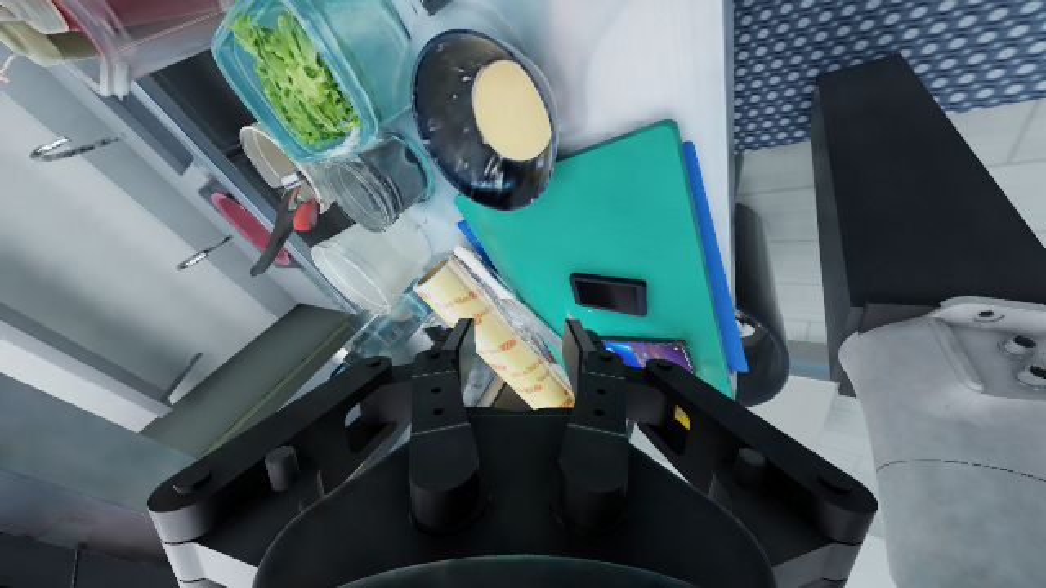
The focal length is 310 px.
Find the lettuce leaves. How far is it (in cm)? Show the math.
Position in the image: (301, 82)
Edges: (290, 65), (325, 96)
Apparent size = sqrt((325 - 290)**2 + (96 - 65)**2) = 47 px
Real size ~ 4.6 cm
Depth = focal length * real size / apparent size = 310 * 4.6 / 47 = 30.3 cm
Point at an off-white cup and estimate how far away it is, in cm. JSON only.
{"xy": [275, 164], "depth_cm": 53.4}
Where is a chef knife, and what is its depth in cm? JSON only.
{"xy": [553, 338], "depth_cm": 63.5}
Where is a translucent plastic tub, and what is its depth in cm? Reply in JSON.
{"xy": [366, 273], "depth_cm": 53.9}
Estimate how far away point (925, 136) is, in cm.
48.7
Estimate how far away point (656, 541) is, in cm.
5.1
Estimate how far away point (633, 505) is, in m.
0.057
